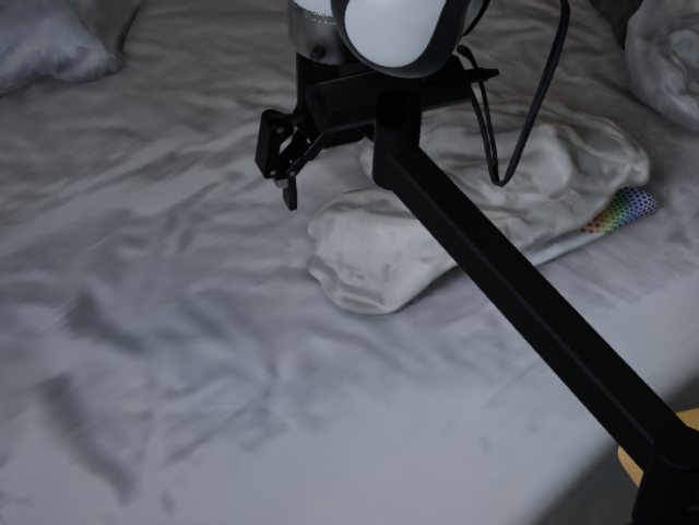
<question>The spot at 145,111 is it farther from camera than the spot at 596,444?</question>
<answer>yes</answer>
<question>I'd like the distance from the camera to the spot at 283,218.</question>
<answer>around 1.35m</answer>
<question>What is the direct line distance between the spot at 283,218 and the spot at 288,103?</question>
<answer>around 0.22m</answer>
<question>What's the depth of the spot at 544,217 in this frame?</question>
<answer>around 1.28m</answer>
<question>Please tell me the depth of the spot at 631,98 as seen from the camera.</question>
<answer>around 1.55m</answer>
